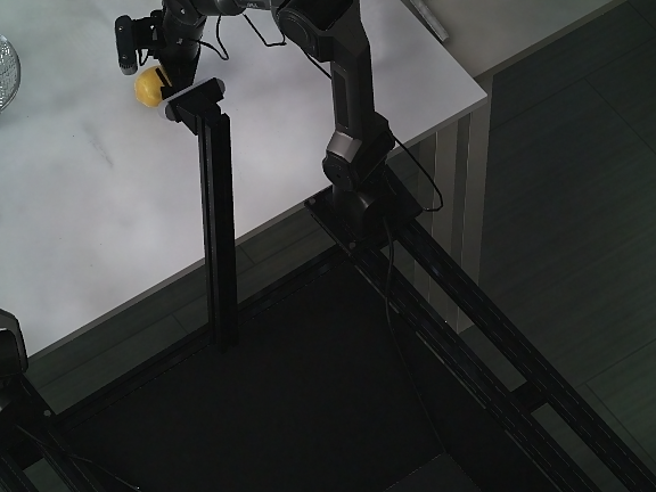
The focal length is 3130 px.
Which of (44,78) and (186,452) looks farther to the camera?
(44,78)

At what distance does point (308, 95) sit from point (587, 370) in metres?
0.878

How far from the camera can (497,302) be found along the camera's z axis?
5.235m

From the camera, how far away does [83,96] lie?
4537 millimetres

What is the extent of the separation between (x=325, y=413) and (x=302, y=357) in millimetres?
97

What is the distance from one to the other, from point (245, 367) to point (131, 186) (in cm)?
33.8

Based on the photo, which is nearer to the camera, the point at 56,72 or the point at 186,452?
the point at 186,452

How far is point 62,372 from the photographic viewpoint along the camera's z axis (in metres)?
5.154

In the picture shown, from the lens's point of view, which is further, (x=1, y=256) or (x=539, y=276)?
(x=539, y=276)

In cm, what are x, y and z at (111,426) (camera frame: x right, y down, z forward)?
(-29.4, 24.5, 423.8)

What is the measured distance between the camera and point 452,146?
4645 millimetres

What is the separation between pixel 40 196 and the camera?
174.61 inches

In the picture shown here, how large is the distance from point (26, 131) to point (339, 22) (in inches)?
24.80

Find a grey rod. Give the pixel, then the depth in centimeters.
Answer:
[421,6], 462.8 centimeters

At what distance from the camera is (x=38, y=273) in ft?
14.302

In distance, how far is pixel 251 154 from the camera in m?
4.478

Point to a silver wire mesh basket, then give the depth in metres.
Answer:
(2, 107), 4.441 metres

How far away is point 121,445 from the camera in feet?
13.847

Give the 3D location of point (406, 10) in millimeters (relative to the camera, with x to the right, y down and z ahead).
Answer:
(115, -348, 4628)
